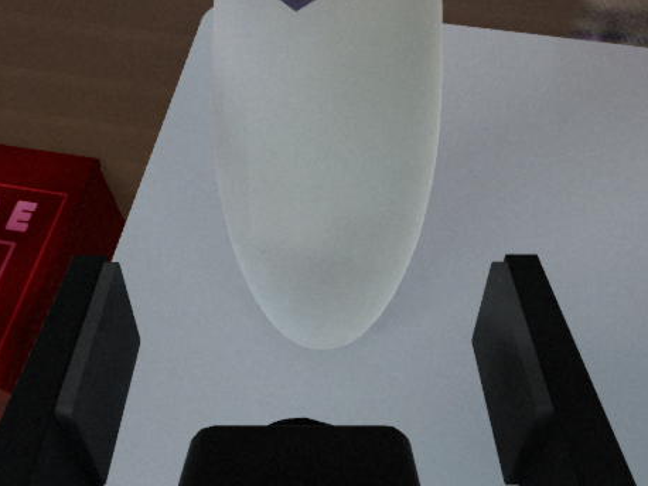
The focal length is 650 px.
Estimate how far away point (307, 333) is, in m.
0.27
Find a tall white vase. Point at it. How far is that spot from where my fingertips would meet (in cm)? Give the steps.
Where the fingertips would meet: at (305, 302), depth ≈ 14.5 cm
Tall white vase: at (343, 230), depth ≈ 19.3 cm
Ahead = object depth − fingertip depth = 19.3 − 14.5 = 4.8 cm
Right of the fingertips ≈ 1.1 cm
Down from the fingertips ≈ -1.6 cm
Distance = √(ahead² + right² + down²) = √(4.8² + 1.1² + (-1.6)²) = 5.2 cm
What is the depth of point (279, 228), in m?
0.20
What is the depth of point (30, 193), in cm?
62.0
